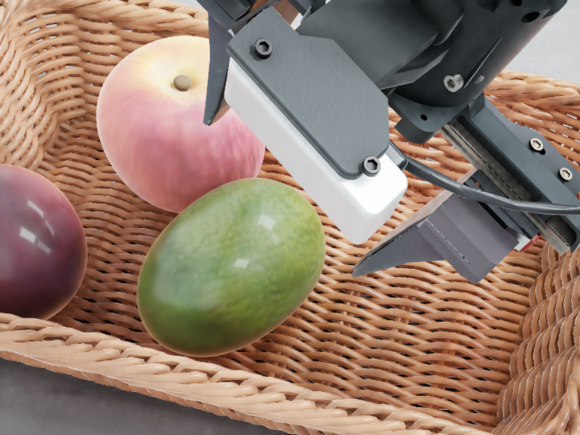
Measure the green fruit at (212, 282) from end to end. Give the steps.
Physical size ≈ 8.4 cm
Opposite edges: (150, 335), (309, 202)
Size in the image = sqrt((309 - 150)^2 + (335 - 202)^2) = 207 px
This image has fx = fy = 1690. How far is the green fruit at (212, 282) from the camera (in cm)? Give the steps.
Depth = focal length * physical size / size in the image = 1690 * 8.4 / 207 = 68.6 cm
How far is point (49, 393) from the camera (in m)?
0.681
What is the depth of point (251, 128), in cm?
50.2
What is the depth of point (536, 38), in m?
0.831
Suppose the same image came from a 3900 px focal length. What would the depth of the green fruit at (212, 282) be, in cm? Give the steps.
Depth = focal length * physical size / size in the image = 3900 * 8.4 / 207 = 158.3 cm
